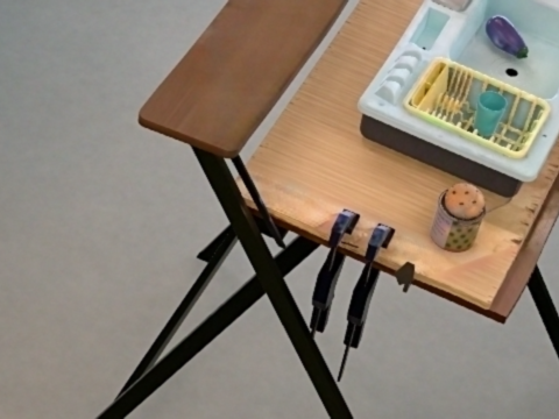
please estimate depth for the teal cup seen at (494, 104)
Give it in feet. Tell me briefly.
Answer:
It's 9.0 feet away.
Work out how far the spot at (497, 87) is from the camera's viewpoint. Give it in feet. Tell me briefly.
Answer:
Maybe 9.0 feet.
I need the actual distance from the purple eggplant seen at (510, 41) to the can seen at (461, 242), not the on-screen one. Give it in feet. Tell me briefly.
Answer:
That's roughly 1.3 feet.
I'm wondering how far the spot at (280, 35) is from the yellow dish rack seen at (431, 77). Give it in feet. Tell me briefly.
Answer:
Close to 0.7 feet.
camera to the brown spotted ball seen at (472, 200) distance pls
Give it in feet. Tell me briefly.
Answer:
8.4 feet, roughly.
